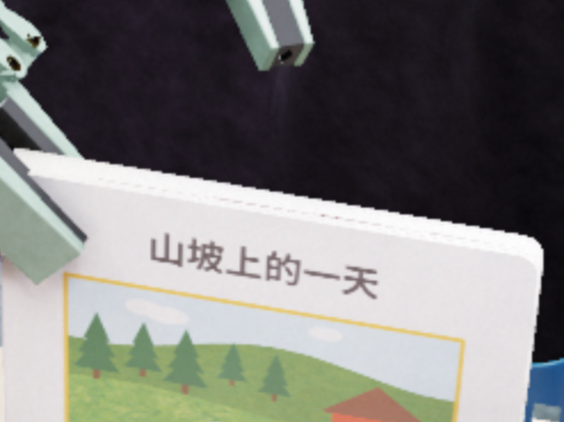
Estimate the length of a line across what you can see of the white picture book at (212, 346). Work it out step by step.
Real size ~ 17.9 cm
Opposite edges: (2, 310), (524, 400)
Apparent size = sqrt((524 - 2)**2 + (400 - 310)**2) = 530 px
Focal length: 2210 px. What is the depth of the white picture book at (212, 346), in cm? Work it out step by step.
Depth = focal length * real size / apparent size = 2210 * 17.9 / 530 = 74.6 cm
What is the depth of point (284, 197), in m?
0.72
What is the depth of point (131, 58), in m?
2.42
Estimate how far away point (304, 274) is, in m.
0.72
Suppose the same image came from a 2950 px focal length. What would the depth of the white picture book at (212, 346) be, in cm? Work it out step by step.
Depth = focal length * real size / apparent size = 2950 * 17.9 / 530 = 99.6 cm
